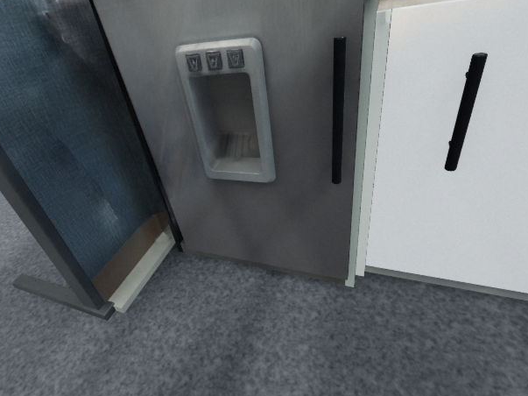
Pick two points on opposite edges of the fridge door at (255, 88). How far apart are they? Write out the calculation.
Real size ≈ 32.2 cm
Edge pixels: (123, 81), (358, 95)
Size in pixels = √((358 - 123)² + (95 - 81)²) = 235 px
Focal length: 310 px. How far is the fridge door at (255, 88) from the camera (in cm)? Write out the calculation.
Distance from the camera = focal length · real size / size in pixels = 310 · 32.2 / 235 = 42.5 cm
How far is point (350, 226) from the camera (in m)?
0.451
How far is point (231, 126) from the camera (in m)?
0.465
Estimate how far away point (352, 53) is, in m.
0.322
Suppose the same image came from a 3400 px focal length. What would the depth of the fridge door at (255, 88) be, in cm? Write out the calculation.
Distance from the camera = focal length · real size / size in pixels = 3400 · 32.2 / 235 = 465.9 cm
